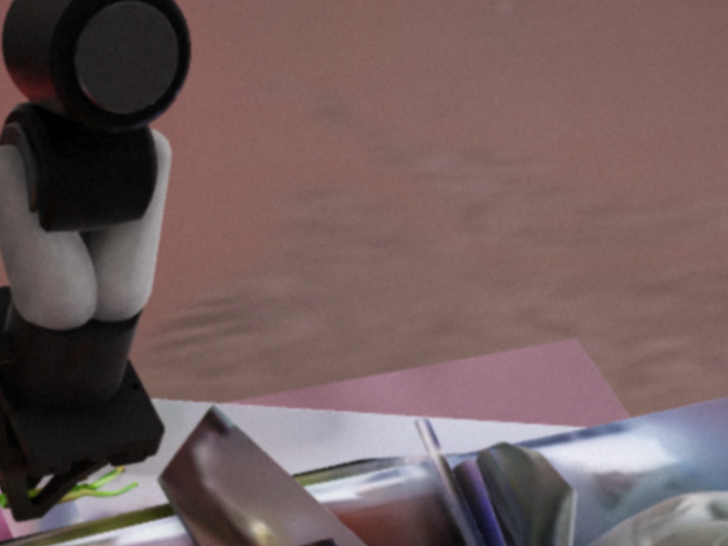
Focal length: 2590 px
(1) Camera-wise, the flat angular slab at column 223, row 463 or the spot at pixel column 241, row 255, which is closer?
Solution: the flat angular slab at column 223, row 463
(2) Camera-to-spot at pixel column 683, row 445 range in cm? Roughly is fine. Say it as you would aloud.
Solution: one hundred forty-seven centimetres
(3) If you measured straight from the flat angular slab at column 223, row 463 to the spot at pixel column 683, row 445 with a ruler, what would you get in cm? Roughly is fine. Say it as you would aloud.
Solution: twenty-eight centimetres
(4) Could you estimate how far the spot at pixel column 324, row 363 is from the camera in cm? Roughly is fine. Say it as you would aloud.
Solution: two hundred forty-six centimetres
(5) Which lies at the greater depth: the spot at pixel column 168, row 97 or the spot at pixel column 387, row 360?
Solution: the spot at pixel column 387, row 360
(6) Let me know the depth of the spot at pixel column 614, row 366. I need it in cm. Roughly is fine. Say it as you would aloud.
Solution: two hundred fifty-seven centimetres
(7) At what distance from the camera does the spot at pixel column 667, row 39 appear in cm? Roughly is fine. Say it as you would aloud.
Solution: two hundred ninety-nine centimetres
